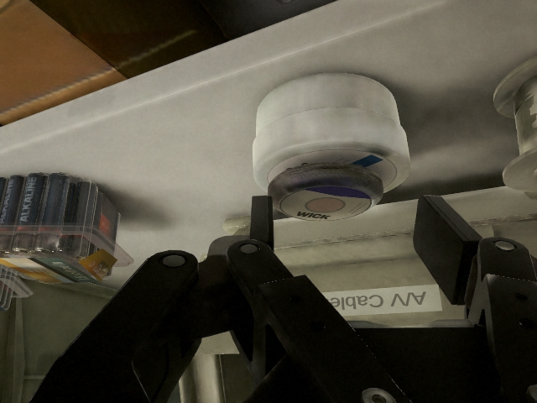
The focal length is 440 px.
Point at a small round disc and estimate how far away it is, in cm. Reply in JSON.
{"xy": [331, 185], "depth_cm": 14.8}
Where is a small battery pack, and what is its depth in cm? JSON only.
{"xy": [76, 230], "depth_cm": 21.2}
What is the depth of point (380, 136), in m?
0.144
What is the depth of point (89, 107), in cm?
18.7
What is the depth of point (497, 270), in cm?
10.4
